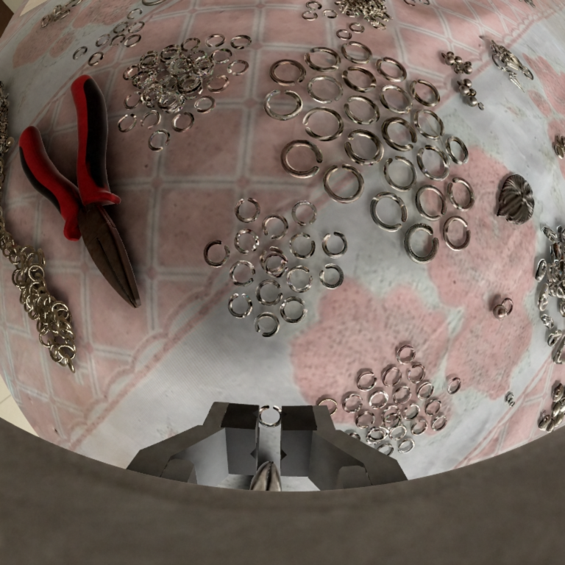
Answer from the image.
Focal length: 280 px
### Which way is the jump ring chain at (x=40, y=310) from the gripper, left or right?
That's left.

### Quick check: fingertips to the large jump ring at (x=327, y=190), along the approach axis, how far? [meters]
About 0.018 meters along the axis.

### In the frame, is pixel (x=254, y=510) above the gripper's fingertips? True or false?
False.

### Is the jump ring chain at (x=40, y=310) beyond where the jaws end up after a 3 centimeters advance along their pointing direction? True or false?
false

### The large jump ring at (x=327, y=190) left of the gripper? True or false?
false

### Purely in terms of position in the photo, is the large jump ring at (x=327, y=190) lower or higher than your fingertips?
The large jump ring at (x=327, y=190) is higher in the photo.

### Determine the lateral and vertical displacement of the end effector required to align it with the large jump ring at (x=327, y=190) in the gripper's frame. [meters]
Shift 0.021 meters right and 0.080 meters up.

